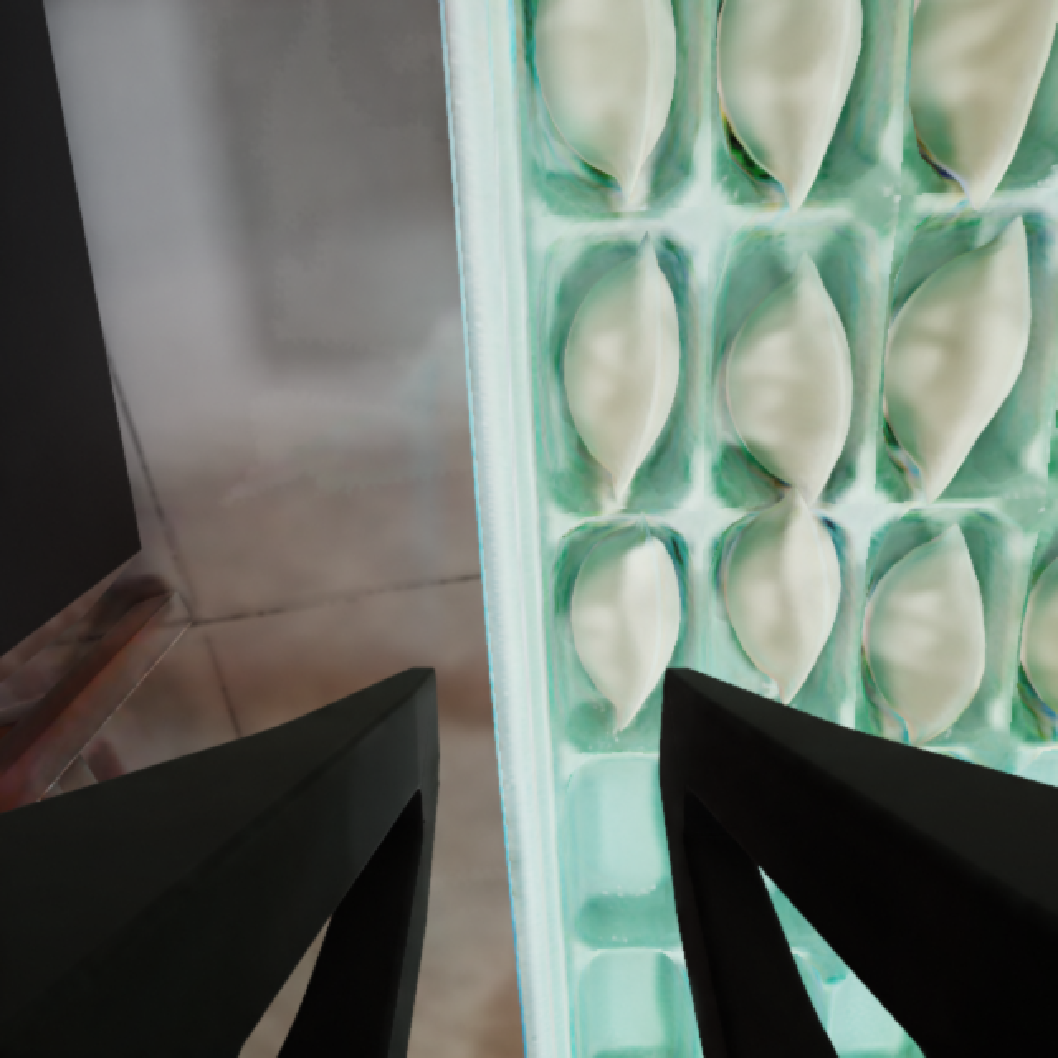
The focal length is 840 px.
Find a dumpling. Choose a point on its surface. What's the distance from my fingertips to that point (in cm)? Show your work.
Where the fingertips would meet: pixel (549, 719), depth ~ 9.6 cm
Dumpling: pixel (609, 65), depth ~ 15.1 cm
Forward = object depth - fingertip depth = 15.1 - 9.6 = 5.5 cm
Right of the fingertips ~ 1.2 cm
Down from the fingertips ~ -10.5 cm
Distance = sqrt(forward**2 + right**2 + down**2) = sqrt(5.5**2 + 1.2**2 + (-10.5)**2) = 11.9 cm
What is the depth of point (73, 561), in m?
0.61
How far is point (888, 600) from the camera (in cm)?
19.3
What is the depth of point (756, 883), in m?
0.08
